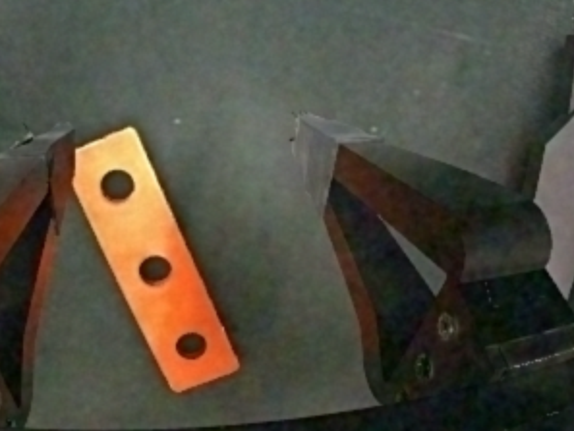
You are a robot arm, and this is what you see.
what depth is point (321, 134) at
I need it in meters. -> Point (321, 134) sits about 0.129 m away.
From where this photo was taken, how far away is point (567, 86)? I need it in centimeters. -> Maybe 21.2 cm.
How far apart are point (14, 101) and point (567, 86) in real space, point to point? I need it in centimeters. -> About 22.8 cm, straight-line.
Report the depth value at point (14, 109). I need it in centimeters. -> About 17.7 cm from the camera.
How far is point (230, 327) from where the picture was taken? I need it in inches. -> Its depth is about 8.7 in.
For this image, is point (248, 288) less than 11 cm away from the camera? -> No.
